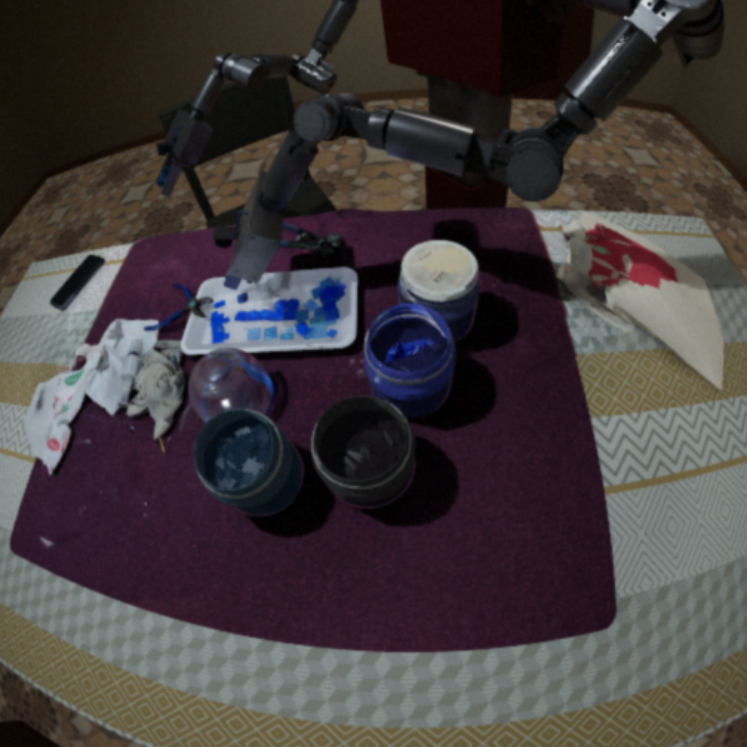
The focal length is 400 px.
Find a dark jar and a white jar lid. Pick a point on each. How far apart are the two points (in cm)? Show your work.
Dark jar: pixel (359, 429), depth ≈ 44.3 cm
White jar lid: pixel (439, 269), depth ≈ 49.3 cm
Offset across the image ≈ 21.2 cm
Depth offset = 49.3 - 44.3 = 5.0 cm
Total distance = sqrt(offset across the image^2 + depth offset^2) = sqrt(21.2^2 + 5.0^2) = 21.8 cm
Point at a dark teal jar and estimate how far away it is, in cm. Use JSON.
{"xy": [228, 442], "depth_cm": 43.7}
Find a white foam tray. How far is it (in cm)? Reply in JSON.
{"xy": [267, 289], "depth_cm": 66.6}
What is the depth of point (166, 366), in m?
0.57
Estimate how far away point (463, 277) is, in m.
0.48
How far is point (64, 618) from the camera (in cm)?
36.6
